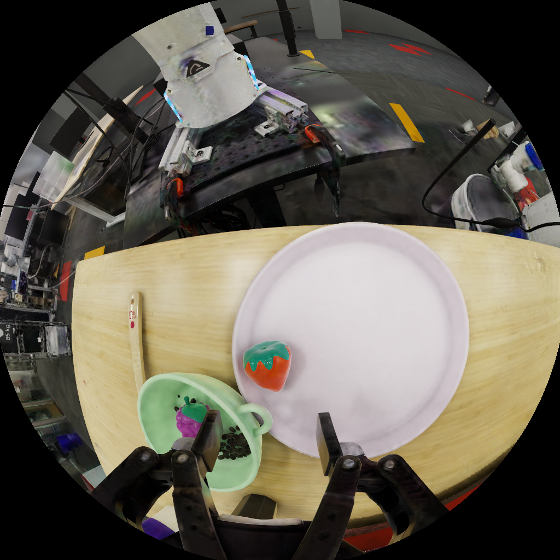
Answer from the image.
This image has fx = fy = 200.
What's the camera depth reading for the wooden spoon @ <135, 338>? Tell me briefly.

About 22 cm.

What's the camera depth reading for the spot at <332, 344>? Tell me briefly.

About 18 cm.

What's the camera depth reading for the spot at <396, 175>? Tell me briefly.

About 102 cm.

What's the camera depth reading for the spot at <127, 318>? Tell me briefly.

About 25 cm.

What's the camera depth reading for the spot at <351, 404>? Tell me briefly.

About 17 cm.

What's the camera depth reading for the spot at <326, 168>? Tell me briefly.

About 27 cm.

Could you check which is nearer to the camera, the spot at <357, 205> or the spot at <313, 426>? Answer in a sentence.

It looks like the spot at <313, 426> is nearer.

